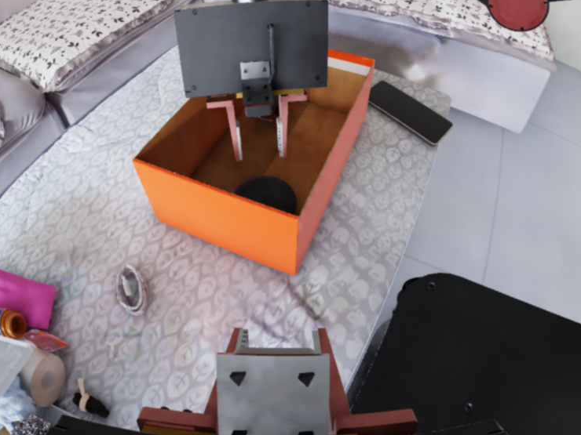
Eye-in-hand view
[request] Tell me the distance from the viewpoint to the black smartphone @ (418, 117). No need to be exact.
[reply] Around 21 inches.
[request] How far is the white coiled cable @ (124, 302) from where the picture was taken? No need to be exact.
[reply] Around 14 inches.
[request] The surface at (201, 430) — depth? No need to be exact.
[reply] Around 4 inches.
